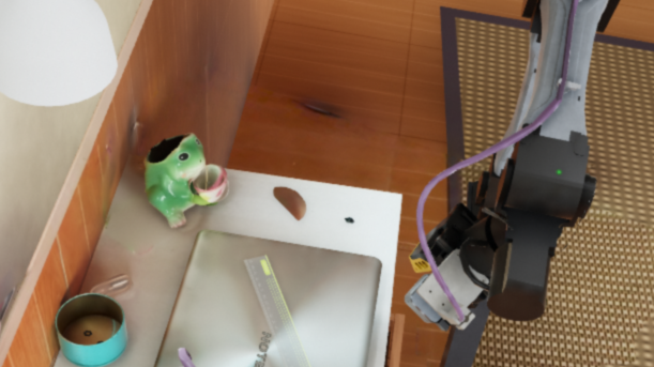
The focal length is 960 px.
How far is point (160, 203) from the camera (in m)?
1.275
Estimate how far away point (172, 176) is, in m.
1.250
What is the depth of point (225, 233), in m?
1.255
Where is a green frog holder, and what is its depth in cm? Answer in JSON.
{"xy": [178, 156], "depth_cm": 124.0}
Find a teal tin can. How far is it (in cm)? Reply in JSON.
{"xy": [84, 319], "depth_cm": 117.0}
